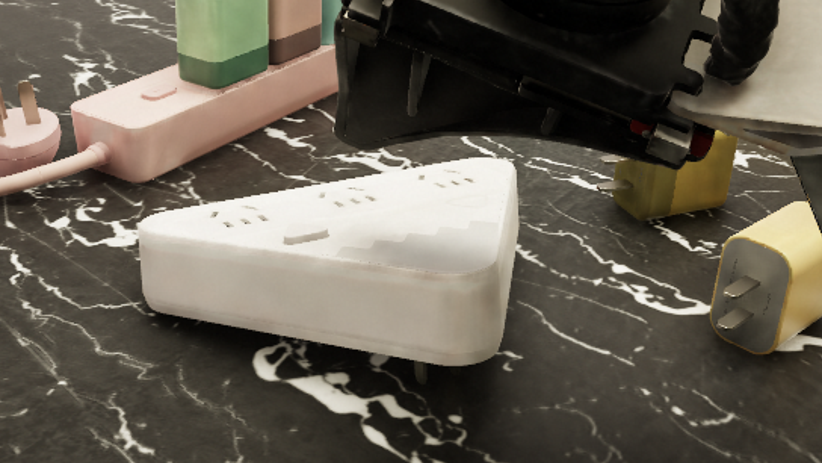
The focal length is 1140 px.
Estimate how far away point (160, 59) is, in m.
0.642
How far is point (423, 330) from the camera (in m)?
0.348
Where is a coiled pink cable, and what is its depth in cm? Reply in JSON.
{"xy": [24, 127], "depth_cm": 49.5}
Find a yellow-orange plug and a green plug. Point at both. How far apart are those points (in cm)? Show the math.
Yellow-orange plug: pixel (778, 285), depth: about 38.6 cm
Green plug: pixel (239, 49), depth: about 52.5 cm
Offset in the image plane: about 23.0 cm
Depth offset = 52.5 - 38.6 = 13.9 cm
Distance = sqrt(offset in the image plane^2 + depth offset^2) = sqrt(23.0^2 + 13.9^2) = 26.9 cm
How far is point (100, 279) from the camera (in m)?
0.427
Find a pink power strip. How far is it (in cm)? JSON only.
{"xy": [114, 121], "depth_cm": 48.8}
